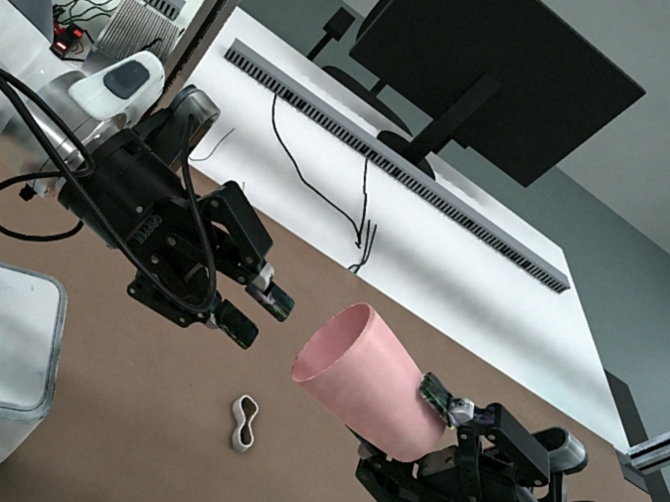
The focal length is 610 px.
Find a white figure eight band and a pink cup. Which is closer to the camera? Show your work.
White figure eight band: pixel (240, 415), depth ≈ 75.4 cm
Pink cup: pixel (335, 357), depth ≈ 49.9 cm
Comparison: 49.9 < 75.4
Closer to the camera: pink cup
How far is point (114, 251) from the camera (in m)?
0.82
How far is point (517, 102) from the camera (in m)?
1.46
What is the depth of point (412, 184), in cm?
148.6
